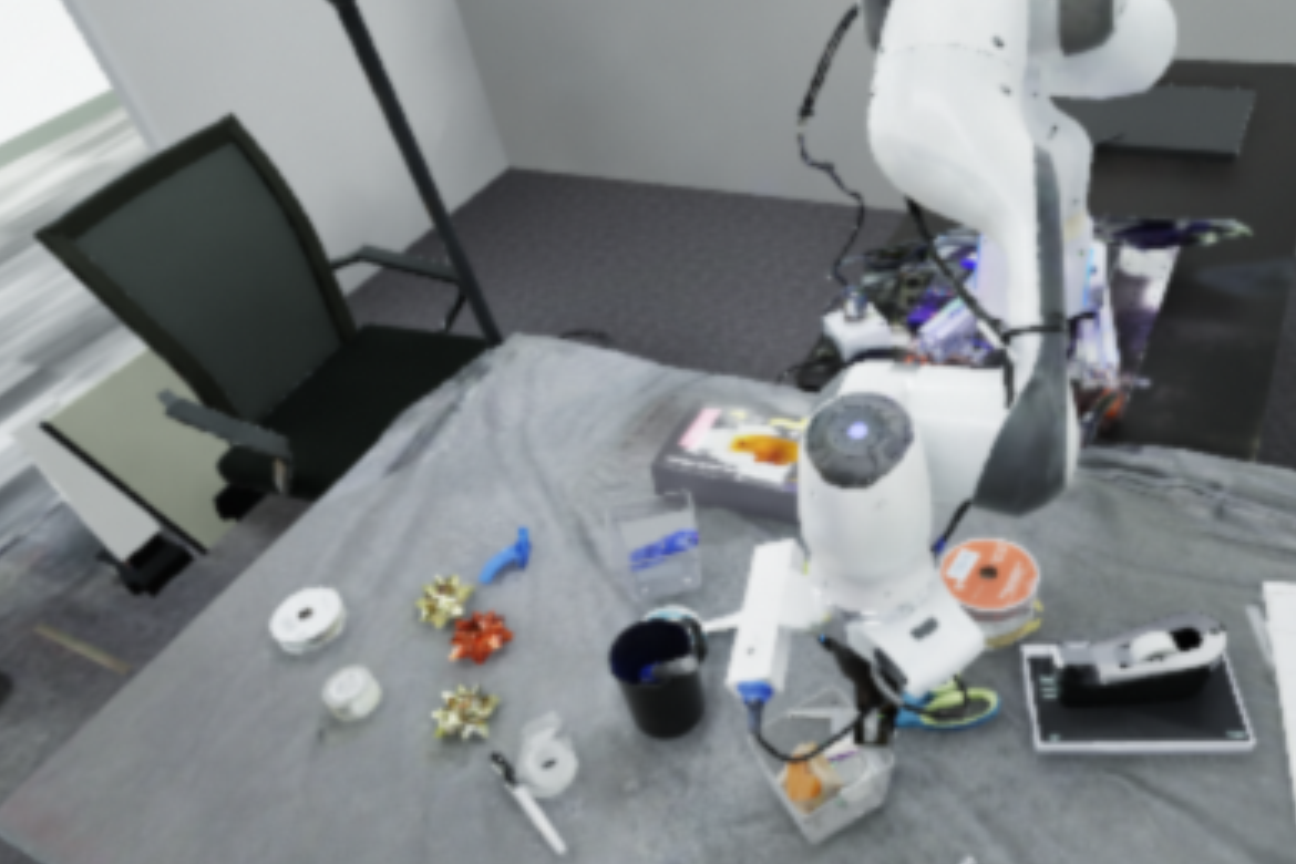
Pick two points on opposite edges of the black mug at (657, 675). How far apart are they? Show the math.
Physical size ~ 12.0 cm
Opposite edges: (657, 618), (657, 740)
Apparent size = 740 - 618 = 122 px
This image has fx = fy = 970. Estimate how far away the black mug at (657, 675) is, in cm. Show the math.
Depth = focal length * physical size / apparent size = 970 * 12.0 / 122 = 95.4 cm
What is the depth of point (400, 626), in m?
1.14
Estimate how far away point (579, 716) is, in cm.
101.7
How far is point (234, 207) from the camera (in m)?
1.85
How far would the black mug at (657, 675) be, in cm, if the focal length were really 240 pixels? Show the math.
Depth = focal length * physical size / apparent size = 240 * 12.0 / 122 = 23.6 cm
